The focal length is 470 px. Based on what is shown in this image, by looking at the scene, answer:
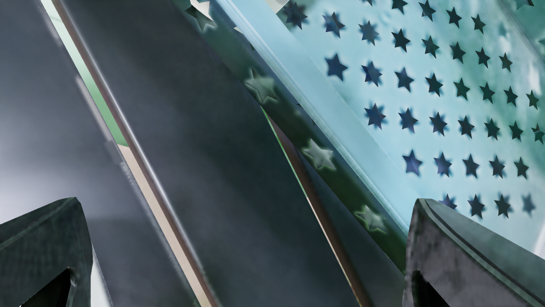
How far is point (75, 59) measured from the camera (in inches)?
27.02

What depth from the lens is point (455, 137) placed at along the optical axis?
0.21 m

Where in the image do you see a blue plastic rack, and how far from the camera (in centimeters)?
(295, 77), 12.1 centimeters

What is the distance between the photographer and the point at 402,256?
16.2 cm

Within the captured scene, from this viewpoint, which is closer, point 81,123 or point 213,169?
point 81,123

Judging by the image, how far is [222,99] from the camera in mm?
200

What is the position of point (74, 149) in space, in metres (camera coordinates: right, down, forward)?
(-0.069, -0.001, 0.166)

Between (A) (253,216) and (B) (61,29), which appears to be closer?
(A) (253,216)

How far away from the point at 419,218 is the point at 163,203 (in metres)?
0.12

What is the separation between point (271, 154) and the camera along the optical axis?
0.678 feet

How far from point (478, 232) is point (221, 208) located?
134 mm

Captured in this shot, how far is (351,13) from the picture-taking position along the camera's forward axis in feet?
0.64

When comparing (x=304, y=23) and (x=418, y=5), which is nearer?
(x=304, y=23)

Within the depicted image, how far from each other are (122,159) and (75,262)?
0.10 metres

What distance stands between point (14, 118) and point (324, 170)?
105 millimetres

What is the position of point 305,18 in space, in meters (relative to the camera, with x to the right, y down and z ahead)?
(0.012, -0.051, 0.180)

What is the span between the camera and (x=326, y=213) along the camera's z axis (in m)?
0.21

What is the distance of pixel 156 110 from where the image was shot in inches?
7.26
